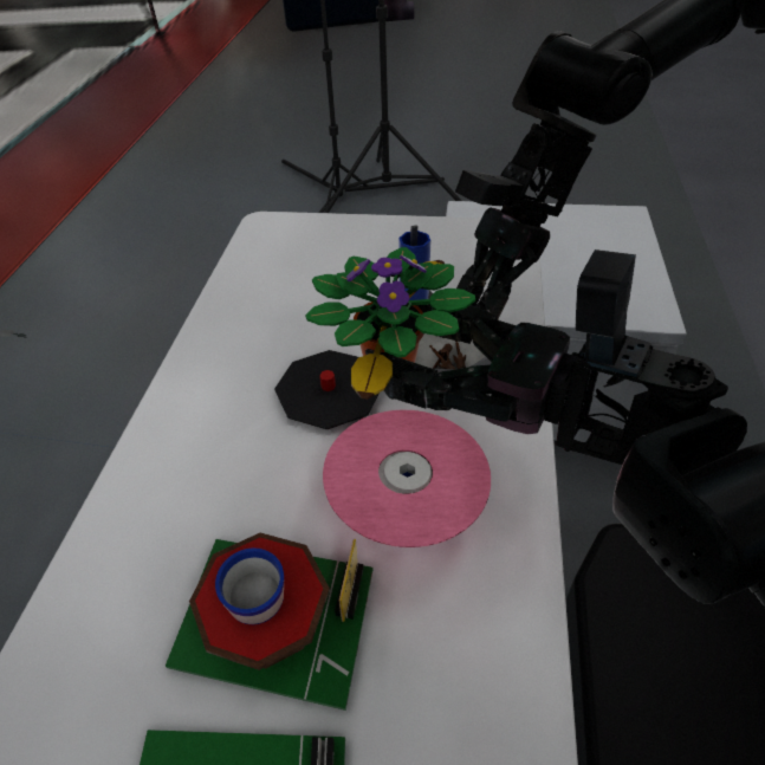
1. Which is nearer to the camera, would you say: the leaf located at [369, 381] or the pink disc? Use a full sentence.
Between the pink disc and the leaf located at [369, 381], the nearer to the camera turns out to be the leaf.
2. What's the actual width across the pink disc? Tell me briefly.
The breadth of the pink disc is about 7.6 inches.
3. How far does the potted plant lie from the point of view of this shot? Use a full sentence.
Measured from the camera, the potted plant is 21.0 inches away.
